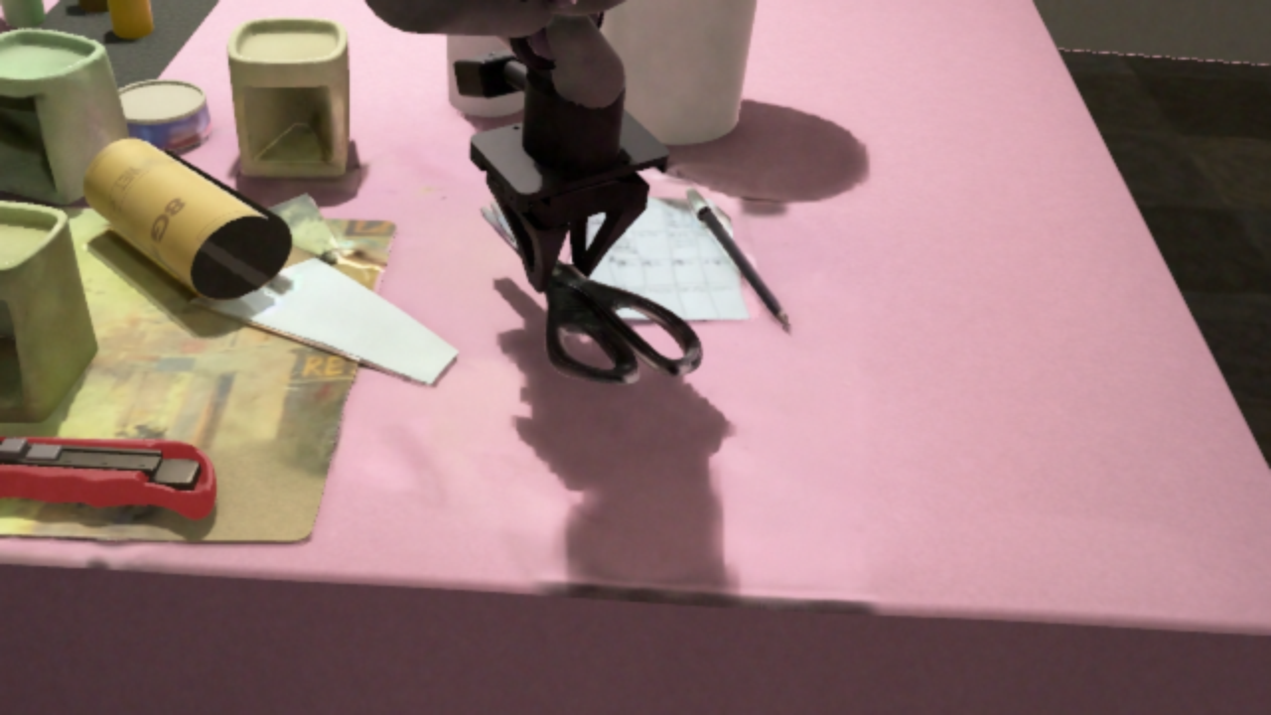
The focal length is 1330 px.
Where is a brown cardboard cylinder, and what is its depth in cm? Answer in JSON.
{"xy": [249, 237], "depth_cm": 90.3}
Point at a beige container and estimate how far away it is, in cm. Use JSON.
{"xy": [290, 134], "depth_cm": 103.0}
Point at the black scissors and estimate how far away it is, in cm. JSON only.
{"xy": [592, 298], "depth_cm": 81.5}
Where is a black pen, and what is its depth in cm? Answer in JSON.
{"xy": [711, 219], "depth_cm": 96.7}
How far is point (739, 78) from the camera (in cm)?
108.1
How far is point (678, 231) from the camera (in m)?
0.973
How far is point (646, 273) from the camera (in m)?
0.923
